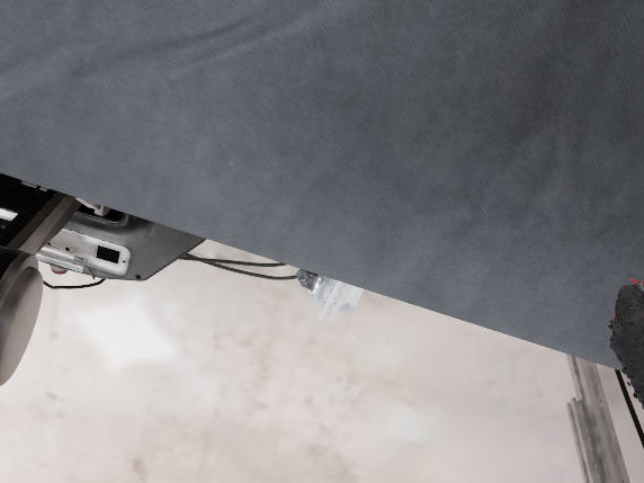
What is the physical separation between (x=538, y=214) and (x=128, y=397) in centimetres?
181.2

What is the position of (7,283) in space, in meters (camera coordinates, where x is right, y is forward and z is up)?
(-0.250, 0.536, -0.033)

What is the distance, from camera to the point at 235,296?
1615mm

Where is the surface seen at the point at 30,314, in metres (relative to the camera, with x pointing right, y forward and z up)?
(-0.255, 0.594, -0.064)

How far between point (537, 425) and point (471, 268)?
169.2 cm

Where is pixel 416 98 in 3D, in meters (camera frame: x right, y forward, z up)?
(0.031, 0.230, 0.047)

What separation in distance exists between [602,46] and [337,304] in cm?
121.9

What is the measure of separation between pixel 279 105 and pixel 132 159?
0.06 meters

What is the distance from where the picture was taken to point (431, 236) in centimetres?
26.6

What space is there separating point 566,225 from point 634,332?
16.5 centimetres

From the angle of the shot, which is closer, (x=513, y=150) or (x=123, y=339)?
(x=513, y=150)

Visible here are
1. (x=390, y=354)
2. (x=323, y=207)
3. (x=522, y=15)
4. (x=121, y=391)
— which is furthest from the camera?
(x=121, y=391)

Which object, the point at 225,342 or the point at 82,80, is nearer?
the point at 82,80

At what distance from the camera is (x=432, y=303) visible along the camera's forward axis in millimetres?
289

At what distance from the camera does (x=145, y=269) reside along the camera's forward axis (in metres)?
1.10

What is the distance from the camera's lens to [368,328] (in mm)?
1649

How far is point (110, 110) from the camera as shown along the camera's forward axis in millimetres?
240

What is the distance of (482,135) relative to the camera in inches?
9.32

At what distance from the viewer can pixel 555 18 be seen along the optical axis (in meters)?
0.21

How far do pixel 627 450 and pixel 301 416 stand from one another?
84.5cm

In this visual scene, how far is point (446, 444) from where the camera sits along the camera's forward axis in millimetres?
1914

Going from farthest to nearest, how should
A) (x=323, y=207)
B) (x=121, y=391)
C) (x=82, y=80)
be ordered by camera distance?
(x=121, y=391) → (x=323, y=207) → (x=82, y=80)
